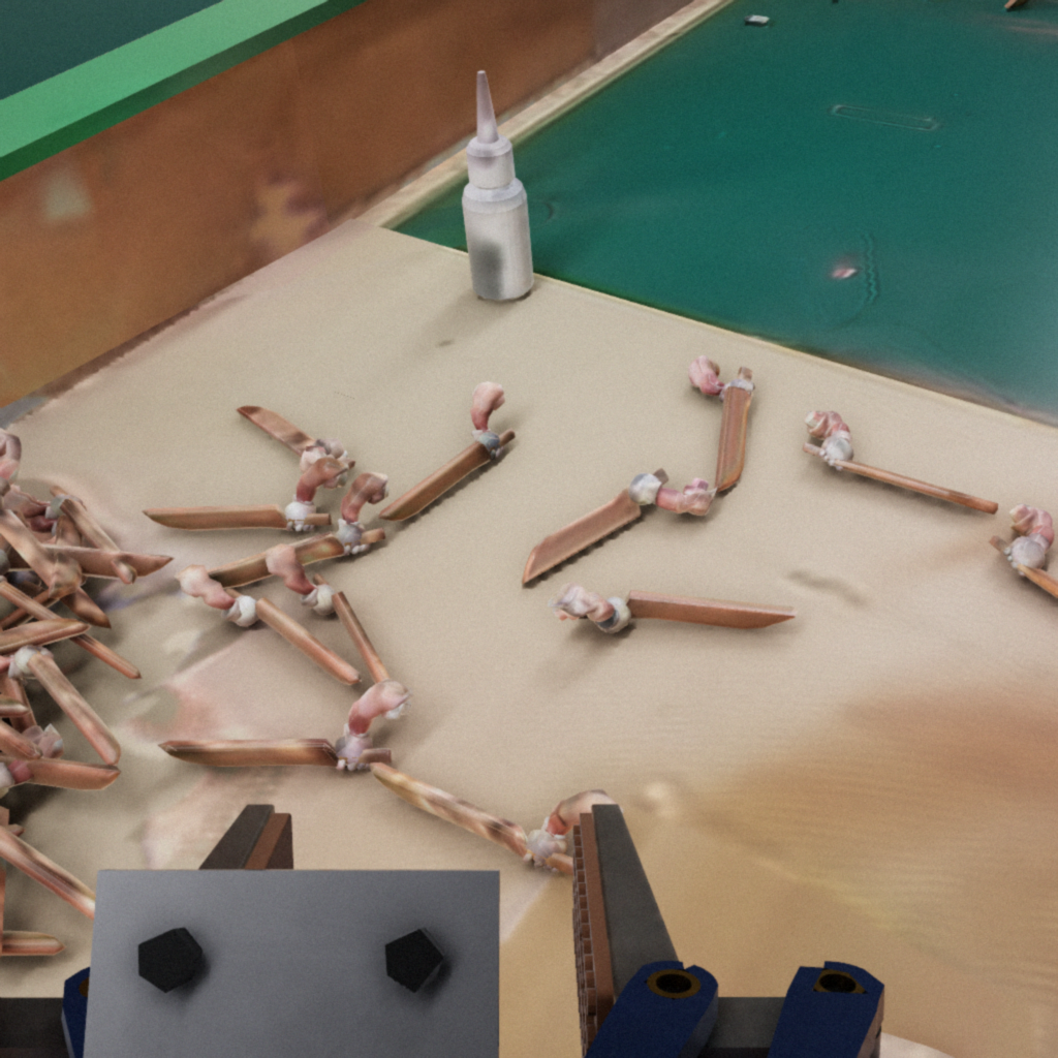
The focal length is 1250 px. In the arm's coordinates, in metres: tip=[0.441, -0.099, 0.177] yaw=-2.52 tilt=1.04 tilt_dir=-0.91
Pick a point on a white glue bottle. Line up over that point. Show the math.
White glue bottle: at (490, 210)
Going straight down, the gripper lands: below the picture
Gap right in the picture ≈ 0.000 m
Gap up in the picture ≈ 0.304 m
Picture right, in the arm's axes = (cos(yaw), sin(yaw)) = (cos(-2.52), sin(-2.52)) = (-0.813, -0.582)
Picture up, in the arm's axes = (-sin(yaw), cos(yaw)) = (0.582, -0.813)
Move = gap right × picture right + gap up × picture up = 0.000 × (-0.813, -0.582) + 0.304 × (0.582, -0.813) = (0.177, -0.247) m
New position = tip + move = (0.441, -0.099) + (0.177, -0.247) = (0.618, -0.346) m
Length of the move = √(0.177² + (-0.247)²) = 0.304 m
Lined up before moving (within 0.02 m)? 0.304 ≥ 0.02, so no
